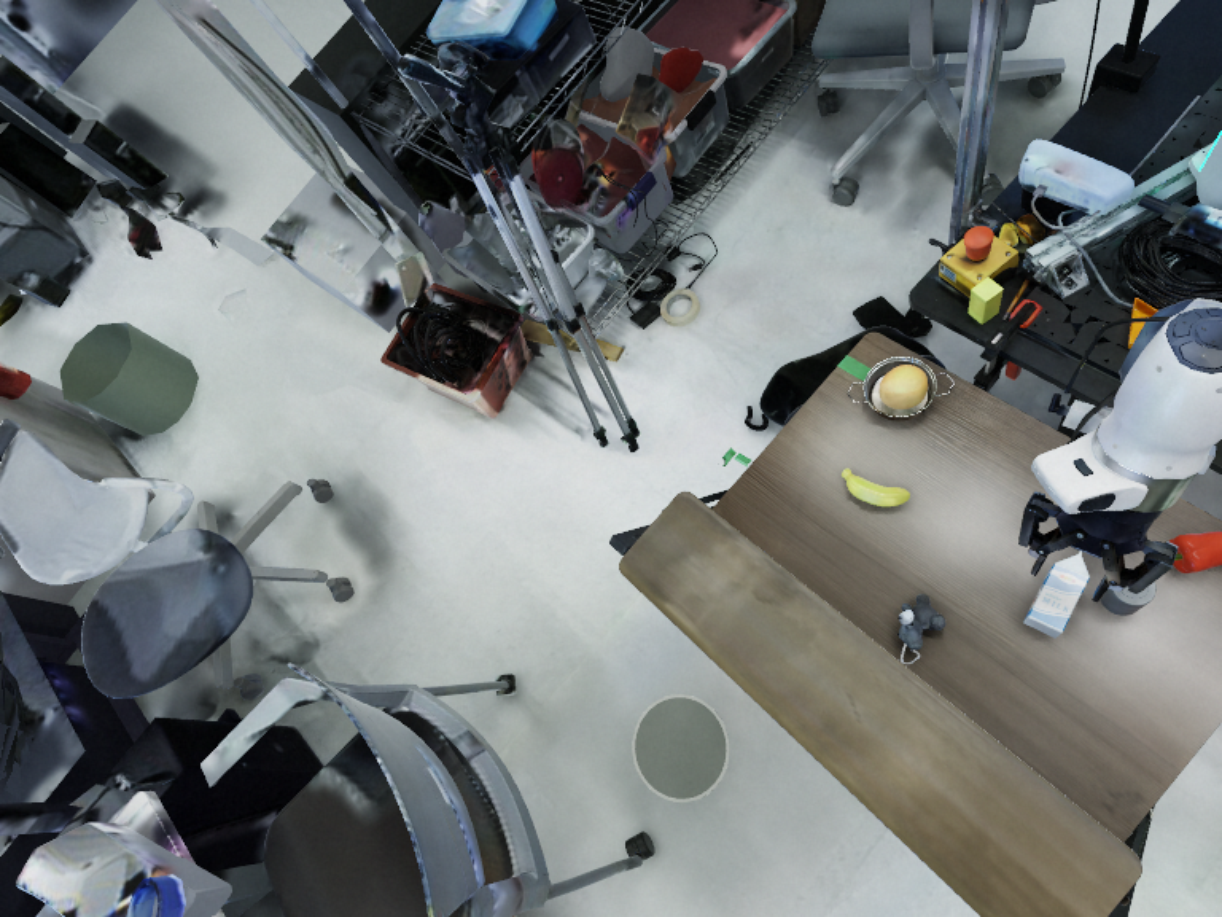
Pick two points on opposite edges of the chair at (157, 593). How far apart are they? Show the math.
True size ≈ 56.4 cm
Edges: (135, 697), (182, 484)
Size in pixels = √((182 - 135)² + (697 - 484)²) = 218 px
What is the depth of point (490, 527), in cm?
210.4
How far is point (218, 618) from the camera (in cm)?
166.2
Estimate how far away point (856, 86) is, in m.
2.093
